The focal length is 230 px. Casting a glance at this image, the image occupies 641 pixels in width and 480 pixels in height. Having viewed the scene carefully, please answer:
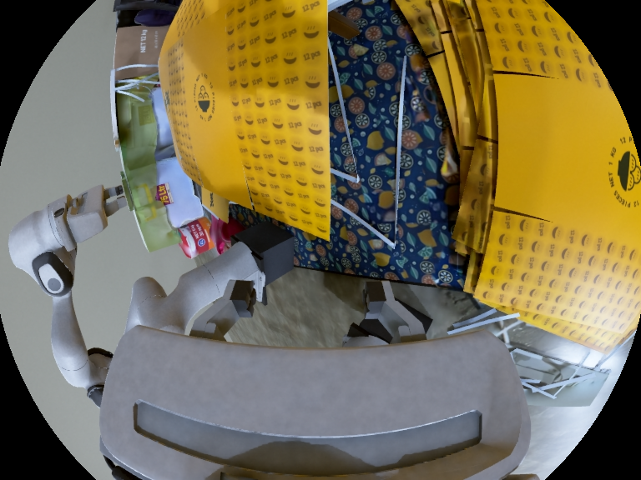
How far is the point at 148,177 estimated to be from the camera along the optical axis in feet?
3.038

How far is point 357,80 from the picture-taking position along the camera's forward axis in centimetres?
38.6

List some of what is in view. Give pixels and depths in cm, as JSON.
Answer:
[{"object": "white trim scraps", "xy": [534, 371], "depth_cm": 30.2}, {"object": "thin white strip", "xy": [344, 117], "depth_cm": 43.4}, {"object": "yellow box sheet", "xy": [263, 62], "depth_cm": 21.3}]

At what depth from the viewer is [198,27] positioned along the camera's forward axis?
23.7 cm

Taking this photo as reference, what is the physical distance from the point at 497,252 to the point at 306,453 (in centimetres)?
37.1

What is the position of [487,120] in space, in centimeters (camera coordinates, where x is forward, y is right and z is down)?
(22.9, 23.8, -17.1)

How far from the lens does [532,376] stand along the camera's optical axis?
1.008ft

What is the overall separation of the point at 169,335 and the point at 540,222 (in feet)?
1.377

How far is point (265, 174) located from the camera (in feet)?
1.181

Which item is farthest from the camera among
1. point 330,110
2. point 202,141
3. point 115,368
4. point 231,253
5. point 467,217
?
point 231,253

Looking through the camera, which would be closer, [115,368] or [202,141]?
[115,368]

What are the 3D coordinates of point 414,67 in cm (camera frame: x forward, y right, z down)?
(30.4, 17.1, -31.4)

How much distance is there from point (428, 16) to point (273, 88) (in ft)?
1.019

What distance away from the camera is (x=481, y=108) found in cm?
23.4

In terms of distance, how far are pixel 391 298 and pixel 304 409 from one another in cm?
7.4

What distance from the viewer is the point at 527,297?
0.270 meters

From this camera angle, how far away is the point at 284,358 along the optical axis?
8.2 centimetres

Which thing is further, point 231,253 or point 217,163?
point 231,253
